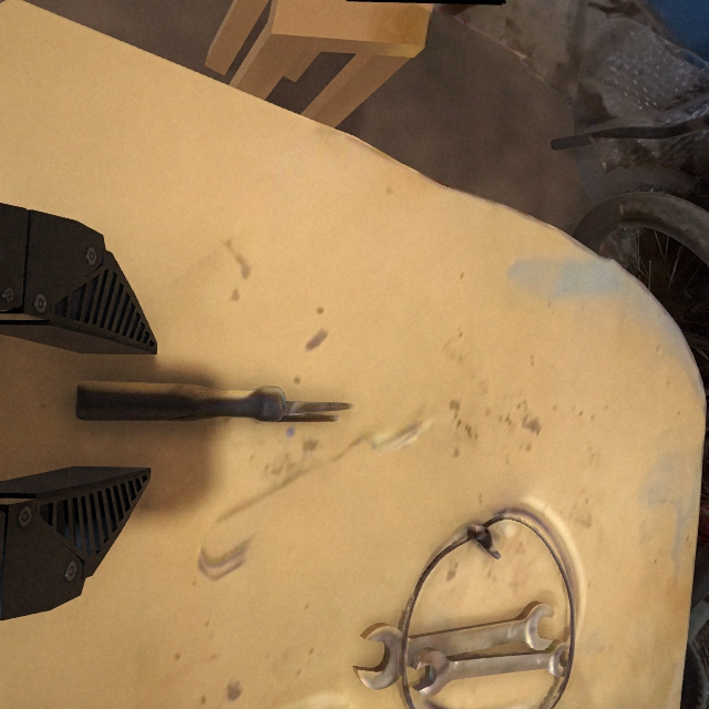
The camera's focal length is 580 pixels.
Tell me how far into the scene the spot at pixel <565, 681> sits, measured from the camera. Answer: 315 mm
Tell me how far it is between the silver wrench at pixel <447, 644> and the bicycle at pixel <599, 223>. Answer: 1065 mm
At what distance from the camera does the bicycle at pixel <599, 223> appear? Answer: 1160 mm
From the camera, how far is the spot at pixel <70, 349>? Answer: 190 mm
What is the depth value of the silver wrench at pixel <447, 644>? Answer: 284 mm
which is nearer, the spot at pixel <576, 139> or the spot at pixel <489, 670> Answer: the spot at pixel <489, 670>
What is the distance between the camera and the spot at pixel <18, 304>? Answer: 126 mm
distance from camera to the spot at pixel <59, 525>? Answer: 144 mm
